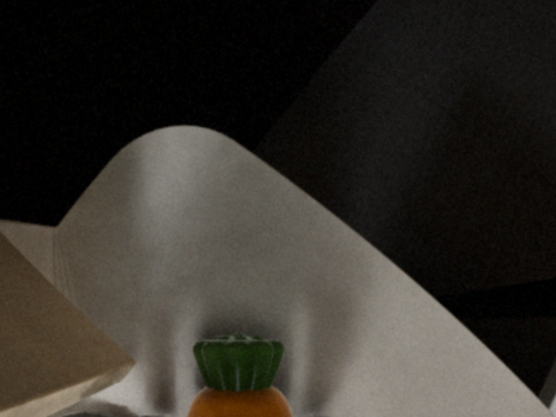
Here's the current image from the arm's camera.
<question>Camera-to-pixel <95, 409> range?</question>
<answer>About 12.7 cm</answer>
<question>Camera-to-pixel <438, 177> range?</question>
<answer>About 79.4 cm</answer>
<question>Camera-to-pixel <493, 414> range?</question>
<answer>About 13.9 cm</answer>
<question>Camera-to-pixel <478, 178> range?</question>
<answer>About 80.5 cm</answer>
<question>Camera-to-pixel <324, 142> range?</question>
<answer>About 79.1 cm</answer>
